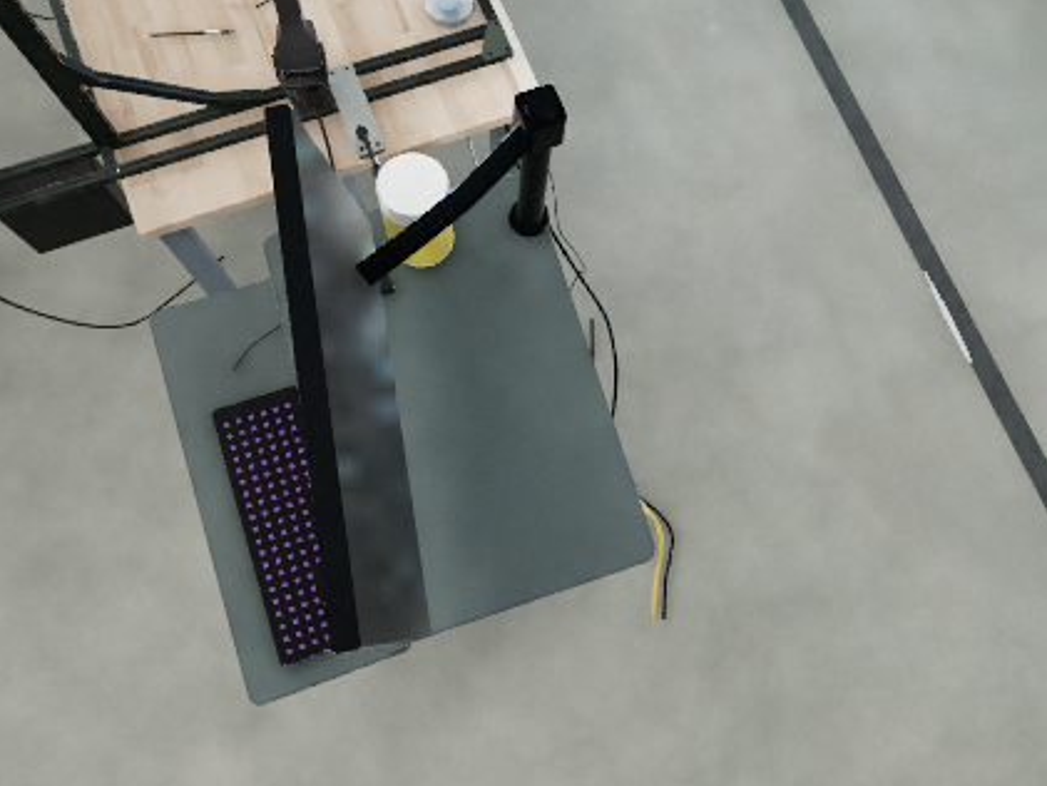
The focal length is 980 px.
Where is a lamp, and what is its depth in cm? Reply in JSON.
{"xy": [448, 6], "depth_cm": 188.9}
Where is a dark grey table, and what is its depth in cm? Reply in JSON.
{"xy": [463, 466], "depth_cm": 154.7}
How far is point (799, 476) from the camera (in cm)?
252.7
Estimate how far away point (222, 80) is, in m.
1.82
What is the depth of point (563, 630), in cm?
234.9
